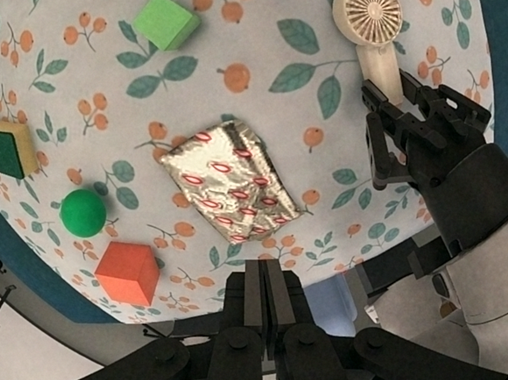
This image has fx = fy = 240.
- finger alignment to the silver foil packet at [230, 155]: left: 2.0 cm and up: 2.2 cm
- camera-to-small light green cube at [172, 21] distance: 15.7 cm
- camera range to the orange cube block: 27.5 cm
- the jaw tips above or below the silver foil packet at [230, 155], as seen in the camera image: below
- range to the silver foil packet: 24.5 cm
